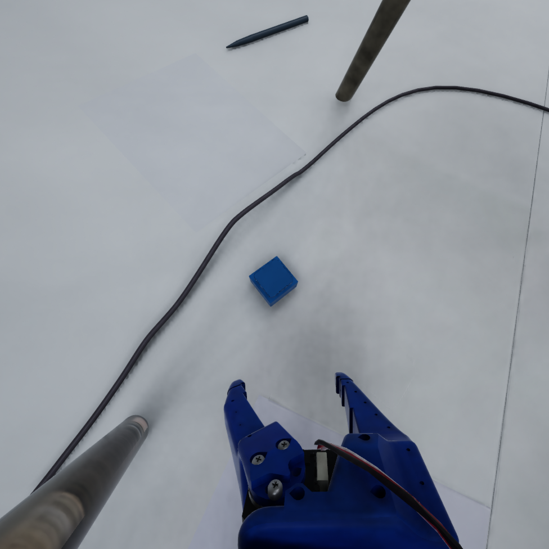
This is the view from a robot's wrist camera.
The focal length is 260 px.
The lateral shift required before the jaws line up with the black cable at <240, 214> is seven centimetres to the left.
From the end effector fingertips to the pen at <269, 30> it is forty-five centimetres.
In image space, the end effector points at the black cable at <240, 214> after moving up.
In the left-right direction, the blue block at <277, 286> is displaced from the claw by three centimetres to the left.
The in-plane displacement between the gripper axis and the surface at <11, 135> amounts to thirty-one centimetres to the left and nineteen centimetres up.
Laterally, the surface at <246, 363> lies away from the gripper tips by six centimetres to the left.
